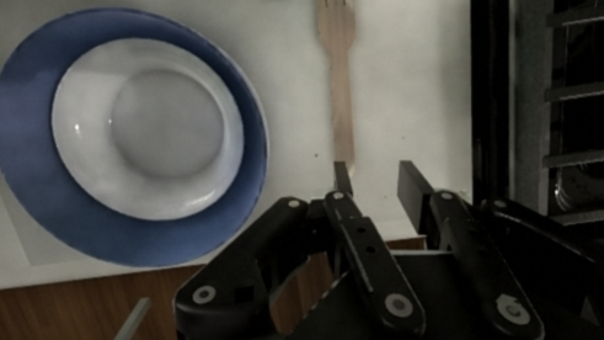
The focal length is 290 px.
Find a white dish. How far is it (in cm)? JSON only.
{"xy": [111, 104], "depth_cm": 23.6}
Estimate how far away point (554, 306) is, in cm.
7.5
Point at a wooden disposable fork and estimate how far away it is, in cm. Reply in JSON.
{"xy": [343, 25], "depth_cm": 22.8}
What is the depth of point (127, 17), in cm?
18.2
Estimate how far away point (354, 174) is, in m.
0.261
